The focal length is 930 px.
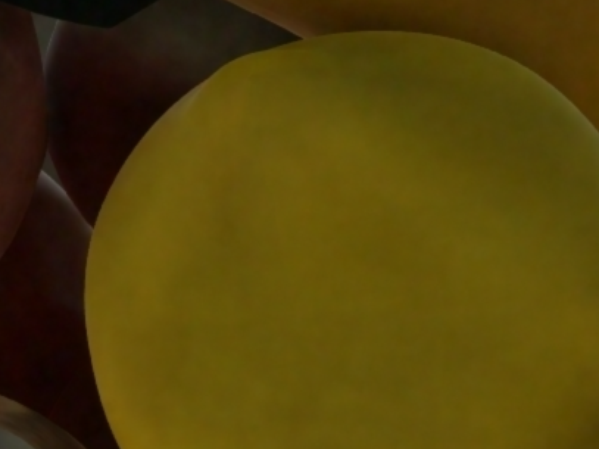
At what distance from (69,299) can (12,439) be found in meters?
0.05

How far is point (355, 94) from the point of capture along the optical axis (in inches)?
3.16

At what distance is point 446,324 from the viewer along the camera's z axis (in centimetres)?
7.5

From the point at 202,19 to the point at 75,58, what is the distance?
0.063 ft

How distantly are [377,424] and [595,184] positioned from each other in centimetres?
2.9

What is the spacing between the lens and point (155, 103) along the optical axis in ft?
0.42

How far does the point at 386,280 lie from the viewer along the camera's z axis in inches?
2.97

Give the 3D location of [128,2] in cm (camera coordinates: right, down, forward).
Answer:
(-1.5, -2.0, 8.3)

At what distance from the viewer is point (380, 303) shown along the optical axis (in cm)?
7.5

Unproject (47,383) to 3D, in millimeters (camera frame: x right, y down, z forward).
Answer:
(-46, 29, 169)

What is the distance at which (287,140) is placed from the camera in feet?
0.25

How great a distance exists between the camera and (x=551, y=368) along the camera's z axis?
0.08m

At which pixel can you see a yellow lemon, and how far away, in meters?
(402, 221), 0.076 meters

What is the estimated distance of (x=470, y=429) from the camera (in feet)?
0.25
